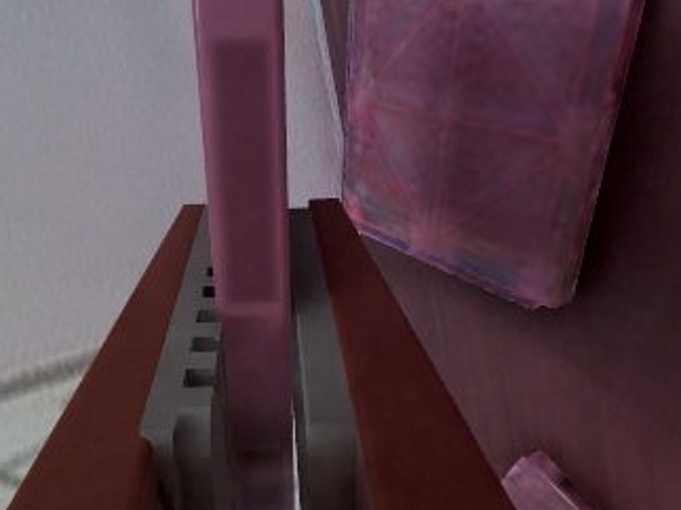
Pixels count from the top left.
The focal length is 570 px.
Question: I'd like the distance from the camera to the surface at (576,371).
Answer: It's 15.2cm away.

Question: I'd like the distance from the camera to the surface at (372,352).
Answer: It's 4.0cm away.

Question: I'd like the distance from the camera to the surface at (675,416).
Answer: It's 13.6cm away.

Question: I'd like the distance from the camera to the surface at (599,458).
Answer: It's 15.3cm away.

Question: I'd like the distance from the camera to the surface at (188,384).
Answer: It's 3.8cm away.

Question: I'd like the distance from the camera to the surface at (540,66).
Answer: It's 12.6cm away.

